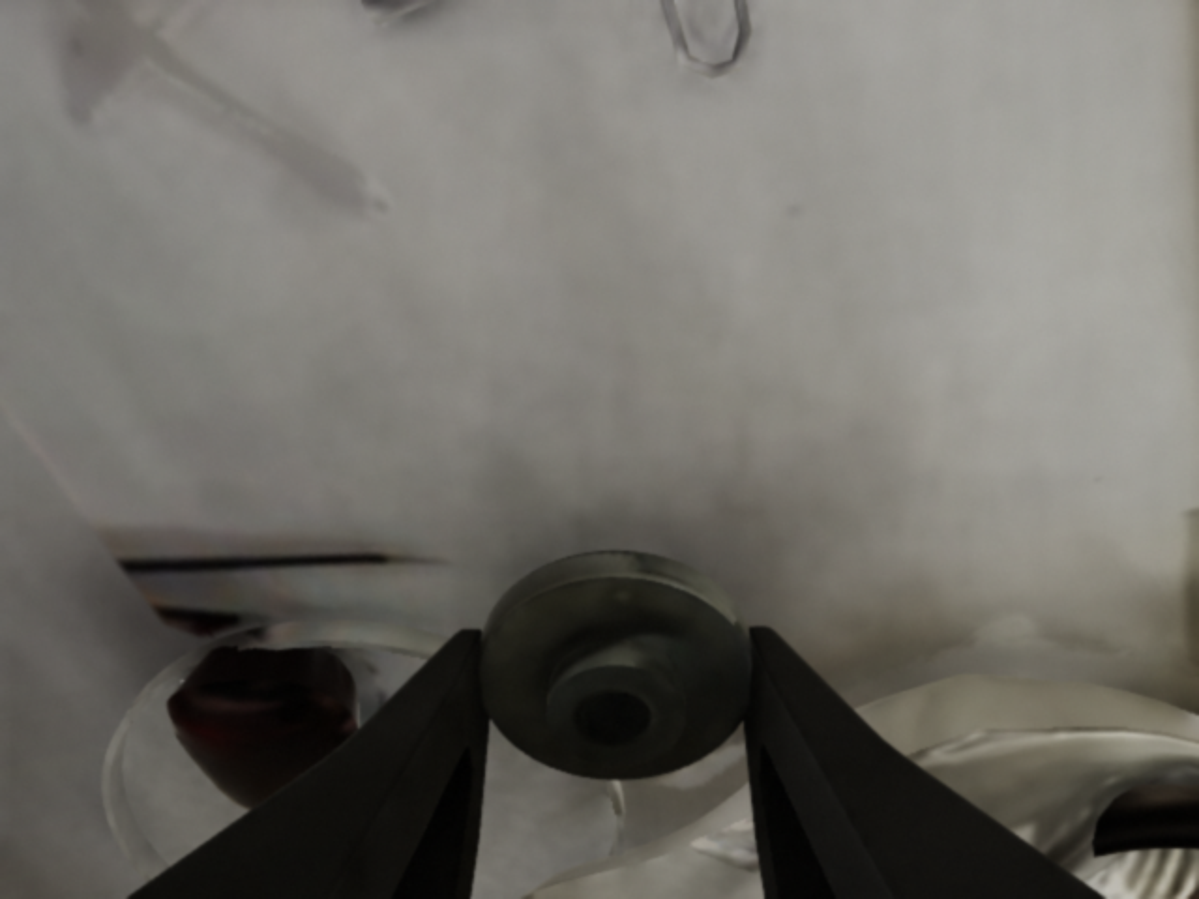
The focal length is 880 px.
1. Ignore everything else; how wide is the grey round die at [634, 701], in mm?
around 34 mm
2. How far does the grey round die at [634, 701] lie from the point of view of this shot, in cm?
around 11.4 cm
